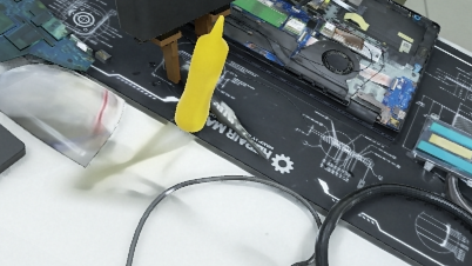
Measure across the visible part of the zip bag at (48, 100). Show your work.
Physical size ≈ 13.1 cm
Edge pixels: (3, 73), (110, 137)
Size in pixels = √((110 − 3)² + (137 − 73)²) = 125 px
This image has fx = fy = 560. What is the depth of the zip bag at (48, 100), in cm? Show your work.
Depth = focal length × physical size / size in pixels = 560 × 13.1 / 125 = 58.7 cm
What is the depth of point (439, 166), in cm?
63.2
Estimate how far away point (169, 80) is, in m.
0.629
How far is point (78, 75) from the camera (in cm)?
59.8
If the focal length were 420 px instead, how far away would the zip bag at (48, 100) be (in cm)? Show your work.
Depth = focal length × physical size / size in pixels = 420 × 13.1 / 125 = 44.0 cm
